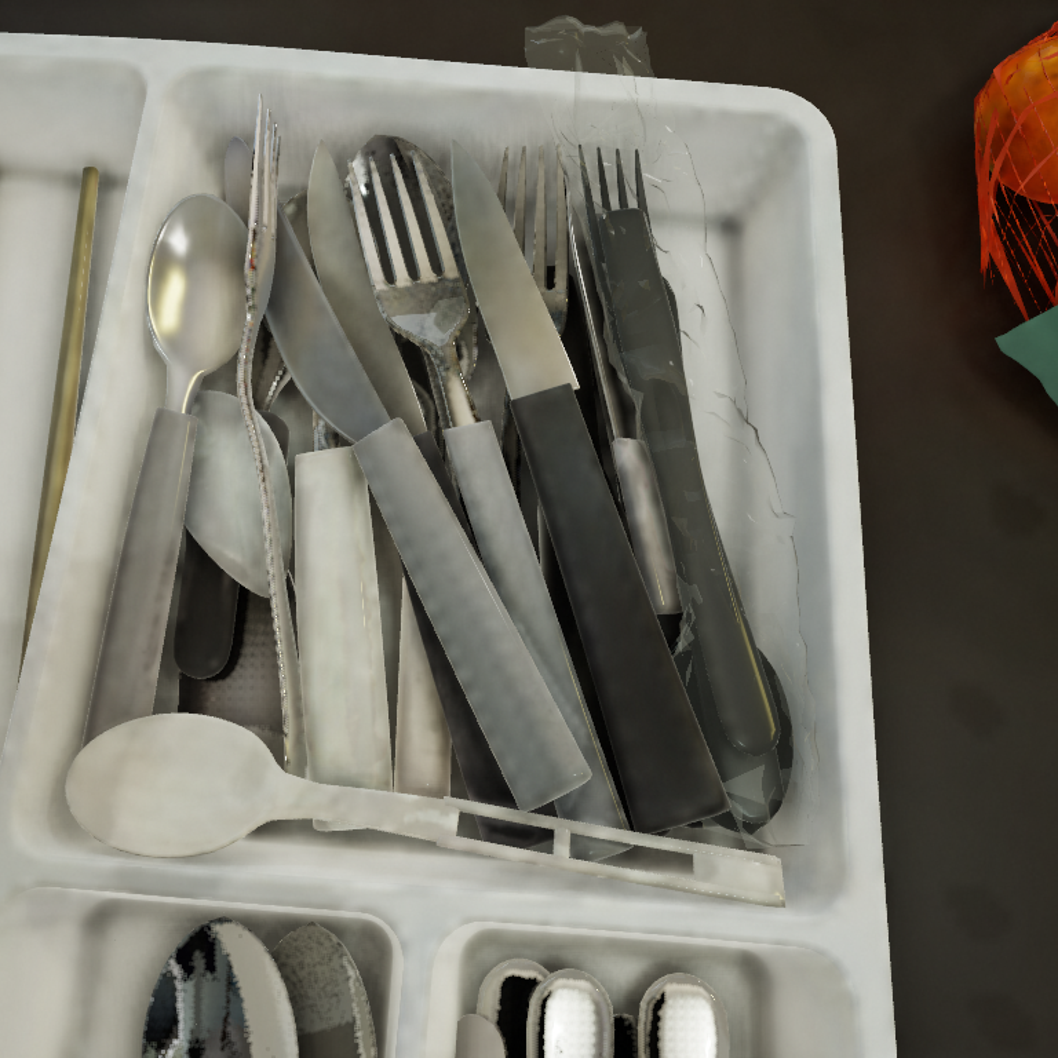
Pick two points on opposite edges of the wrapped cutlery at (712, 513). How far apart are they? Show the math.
Actual size ≈ 21.4 cm
Edge pixels: (600, 26), (789, 845)
Apparent size = sqrt((789 - 600)^2 + (845 - 26)^2) = 841 px
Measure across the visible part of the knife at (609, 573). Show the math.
Actual size ≈ 17.7 cm
Edge pixels: (495, 193), (685, 825)
Apparent size = sqrt((685 - 495)^2 + (825 - 193)^2) = 660 px
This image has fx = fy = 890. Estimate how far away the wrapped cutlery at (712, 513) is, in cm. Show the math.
Distance = focal length * actual size / apparent size = 890 * 21.4 / 841 = 22.6 cm
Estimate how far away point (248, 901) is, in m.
0.187
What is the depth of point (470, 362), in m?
0.265
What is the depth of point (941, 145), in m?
0.306
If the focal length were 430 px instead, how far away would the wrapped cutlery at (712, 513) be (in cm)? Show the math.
Distance = focal length * actual size / apparent size = 430 * 21.4 / 841 = 10.9 cm
